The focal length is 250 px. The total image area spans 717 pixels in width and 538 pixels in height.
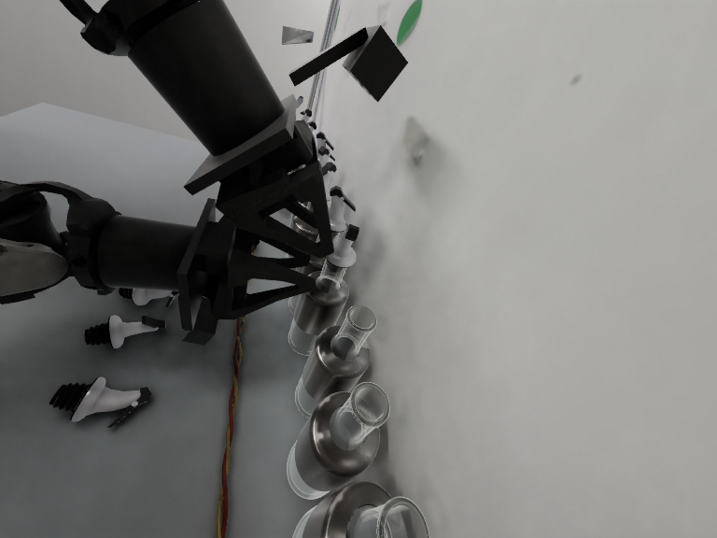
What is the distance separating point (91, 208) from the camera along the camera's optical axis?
0.170 meters

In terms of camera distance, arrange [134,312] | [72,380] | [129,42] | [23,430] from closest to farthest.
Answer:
[129,42] < [23,430] < [72,380] < [134,312]

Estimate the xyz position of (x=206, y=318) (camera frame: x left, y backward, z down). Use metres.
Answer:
(0.160, -0.262, 0.053)

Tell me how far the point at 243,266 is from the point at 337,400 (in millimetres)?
124

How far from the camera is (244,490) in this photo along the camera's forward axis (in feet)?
0.706

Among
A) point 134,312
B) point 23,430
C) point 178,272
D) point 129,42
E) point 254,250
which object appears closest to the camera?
point 129,42

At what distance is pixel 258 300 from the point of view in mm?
224

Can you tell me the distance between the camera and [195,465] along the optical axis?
0.216 m

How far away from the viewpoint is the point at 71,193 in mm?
169

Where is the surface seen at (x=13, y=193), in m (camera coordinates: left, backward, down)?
(0.217, -0.156, -0.047)

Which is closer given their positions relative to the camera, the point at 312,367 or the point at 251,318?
the point at 312,367

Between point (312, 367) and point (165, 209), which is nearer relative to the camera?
point (312, 367)

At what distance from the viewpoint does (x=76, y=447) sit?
200 mm

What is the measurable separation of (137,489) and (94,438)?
5.8cm

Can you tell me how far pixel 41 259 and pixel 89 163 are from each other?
0.448 meters

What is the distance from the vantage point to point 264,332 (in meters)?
0.329

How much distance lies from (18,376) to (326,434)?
283 mm

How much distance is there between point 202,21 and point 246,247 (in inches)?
6.44

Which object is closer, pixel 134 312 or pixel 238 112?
pixel 238 112

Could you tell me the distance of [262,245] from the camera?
454mm

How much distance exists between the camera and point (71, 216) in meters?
0.161

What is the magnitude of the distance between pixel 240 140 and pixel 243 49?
44 mm

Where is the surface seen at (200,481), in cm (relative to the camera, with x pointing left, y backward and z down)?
(13.4, -21.0, 18.0)
